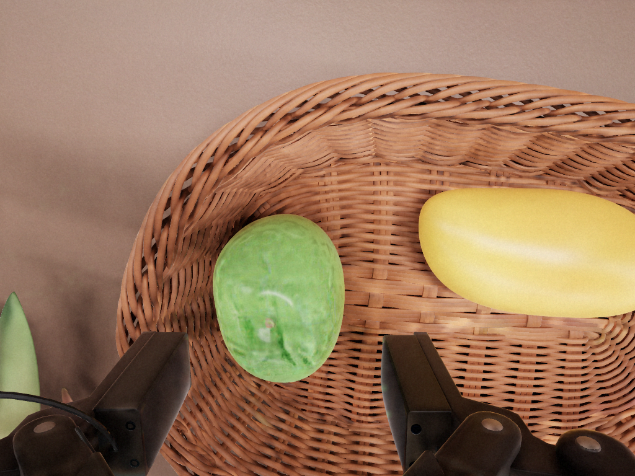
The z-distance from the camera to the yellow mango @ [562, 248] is 21cm.
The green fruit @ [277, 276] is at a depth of 20cm.
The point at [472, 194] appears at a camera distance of 23cm.
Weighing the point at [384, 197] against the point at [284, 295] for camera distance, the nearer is the point at [284, 295].
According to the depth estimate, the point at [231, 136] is 19cm from the camera.
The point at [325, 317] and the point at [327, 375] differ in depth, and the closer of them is the point at [325, 317].
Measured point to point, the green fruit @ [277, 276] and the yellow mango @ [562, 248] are 13cm apart.
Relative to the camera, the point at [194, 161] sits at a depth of 20cm.
